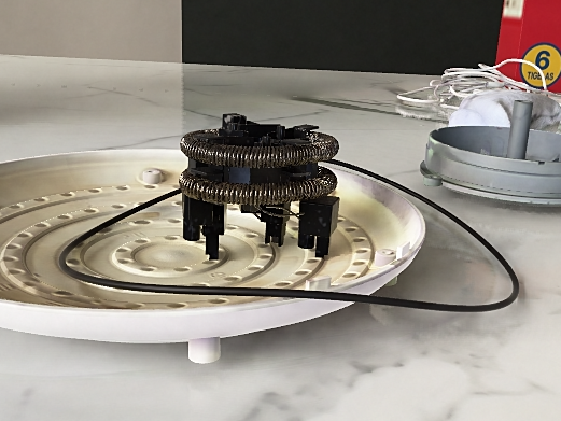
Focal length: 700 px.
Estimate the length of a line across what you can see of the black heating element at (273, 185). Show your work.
Real span ≈ 5.9 cm
Endpoints: (179, 187), (336, 185)
Span in pixels = √((336 − 179)² + (187 − 185)²) = 157 px
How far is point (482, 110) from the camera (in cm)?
55.2
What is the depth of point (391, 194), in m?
0.309
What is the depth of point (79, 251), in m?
0.271
